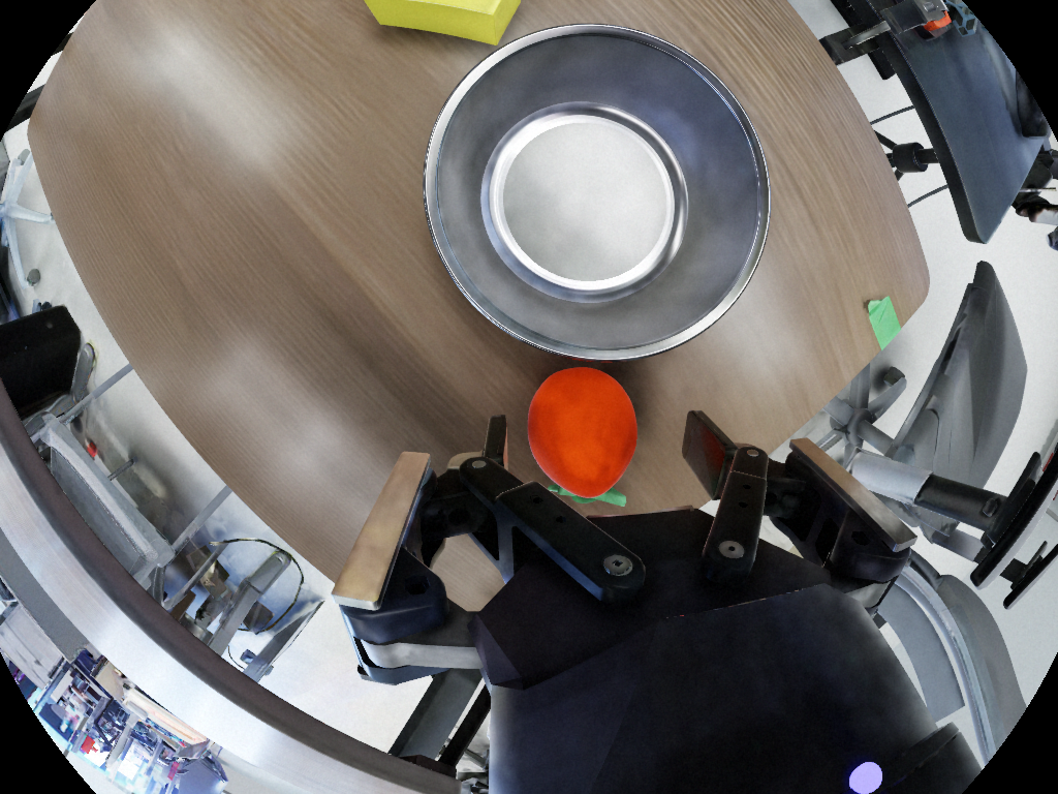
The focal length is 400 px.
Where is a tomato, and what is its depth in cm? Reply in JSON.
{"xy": [569, 441], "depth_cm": 15.1}
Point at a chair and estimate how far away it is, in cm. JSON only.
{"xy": [975, 429], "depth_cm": 44.4}
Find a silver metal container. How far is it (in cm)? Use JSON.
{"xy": [636, 187], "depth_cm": 15.6}
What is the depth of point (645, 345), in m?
0.132
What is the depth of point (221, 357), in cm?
17.8
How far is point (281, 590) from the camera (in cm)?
121.0
